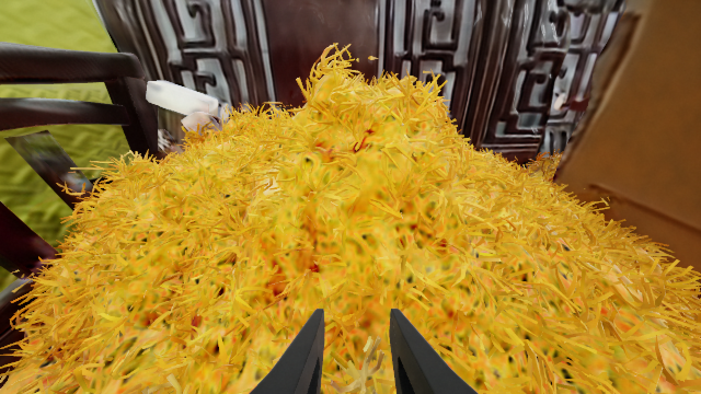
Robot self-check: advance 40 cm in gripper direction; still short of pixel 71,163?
No.
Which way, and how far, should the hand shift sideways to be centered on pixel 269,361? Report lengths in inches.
1.7 in left.
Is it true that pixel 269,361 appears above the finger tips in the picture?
No.
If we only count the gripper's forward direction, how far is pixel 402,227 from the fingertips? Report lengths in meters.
Approximately 0.038 m.
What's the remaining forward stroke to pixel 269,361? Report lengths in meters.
Approximately 0.011 m.
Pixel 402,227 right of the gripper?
Yes.
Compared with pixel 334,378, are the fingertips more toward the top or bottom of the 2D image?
Top.
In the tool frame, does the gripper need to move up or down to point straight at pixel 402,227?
Up.
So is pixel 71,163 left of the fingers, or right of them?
Left.
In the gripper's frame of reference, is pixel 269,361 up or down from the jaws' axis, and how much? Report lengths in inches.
1.5 in down.
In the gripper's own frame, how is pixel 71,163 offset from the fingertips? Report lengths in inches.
13.1 in left, 1.5 in up and 7.2 in forward.
